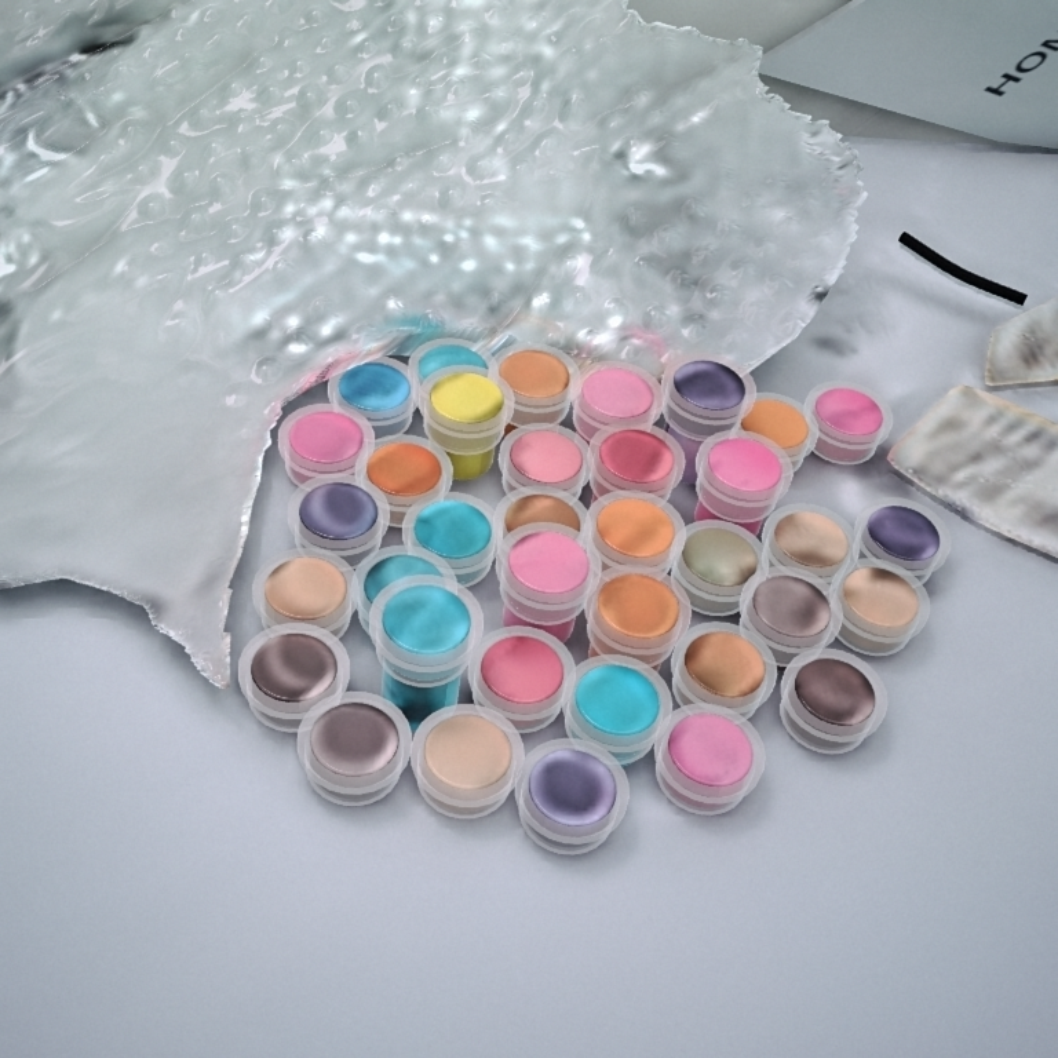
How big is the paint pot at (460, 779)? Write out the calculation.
Real size ≈ 2.6 cm
Edges: (445, 815), (483, 706)
Apparent size = √((483 - 445)² + (815 - 706)²) = 115 px
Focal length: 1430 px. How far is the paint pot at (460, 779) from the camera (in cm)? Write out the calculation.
Depth = focal length · real size / apparent size = 1430 · 2.6 / 115 = 32.3 cm
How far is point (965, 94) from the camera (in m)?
0.508
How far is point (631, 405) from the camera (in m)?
0.379
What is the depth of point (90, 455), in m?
0.357
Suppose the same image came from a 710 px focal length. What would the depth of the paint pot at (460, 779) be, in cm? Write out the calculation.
Depth = focal length · real size / apparent size = 710 · 2.6 / 115 = 16.1 cm
